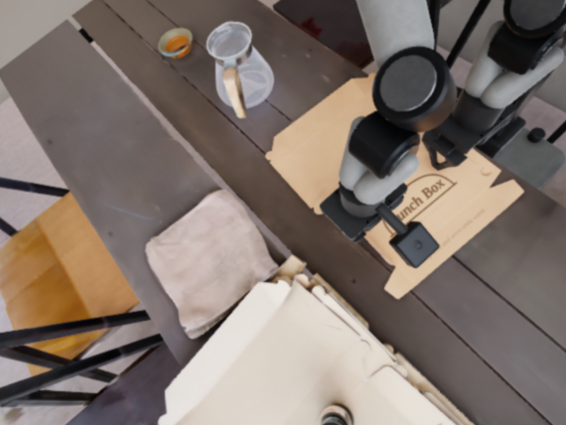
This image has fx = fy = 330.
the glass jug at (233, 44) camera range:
627 millimetres.
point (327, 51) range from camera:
680 millimetres.
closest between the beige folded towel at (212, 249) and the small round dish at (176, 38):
The beige folded towel.
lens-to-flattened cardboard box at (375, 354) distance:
438 millimetres.
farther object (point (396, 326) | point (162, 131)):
Point (162, 131).
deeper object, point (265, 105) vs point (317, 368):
Point (265, 105).
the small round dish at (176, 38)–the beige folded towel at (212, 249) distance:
535 millimetres.
